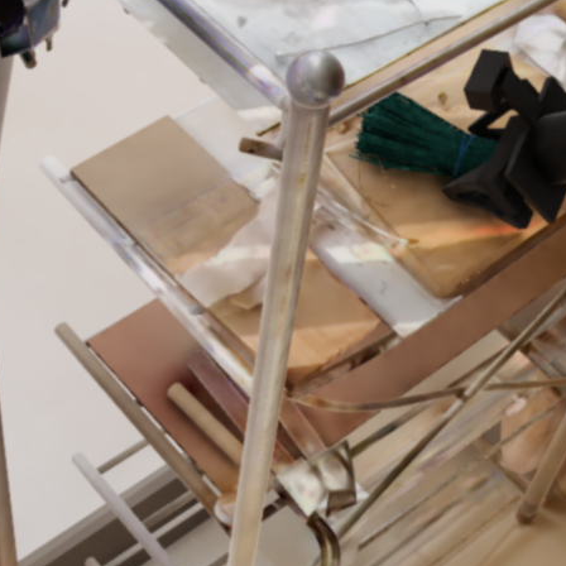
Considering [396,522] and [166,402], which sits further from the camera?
[396,522]

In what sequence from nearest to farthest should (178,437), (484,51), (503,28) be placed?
(503,28) → (484,51) → (178,437)

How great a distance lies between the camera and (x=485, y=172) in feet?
3.831

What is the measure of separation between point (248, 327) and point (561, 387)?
0.807 meters

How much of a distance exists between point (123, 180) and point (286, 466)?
13.13 inches

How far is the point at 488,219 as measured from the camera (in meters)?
1.242

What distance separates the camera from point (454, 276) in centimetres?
120.2

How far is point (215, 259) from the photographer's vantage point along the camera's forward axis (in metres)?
1.191

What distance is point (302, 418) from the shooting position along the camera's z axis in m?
1.419

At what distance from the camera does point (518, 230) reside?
123.8cm

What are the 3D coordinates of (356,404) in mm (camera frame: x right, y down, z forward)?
(67, 111, 1309)

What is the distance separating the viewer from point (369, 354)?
3.840ft

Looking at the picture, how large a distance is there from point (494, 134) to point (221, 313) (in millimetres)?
294

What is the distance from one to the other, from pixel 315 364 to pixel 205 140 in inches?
10.18

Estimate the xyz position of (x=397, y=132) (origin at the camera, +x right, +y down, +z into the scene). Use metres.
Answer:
(0.098, -0.129, 1.235)

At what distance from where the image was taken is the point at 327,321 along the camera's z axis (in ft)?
3.849

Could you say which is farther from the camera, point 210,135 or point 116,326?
point 116,326
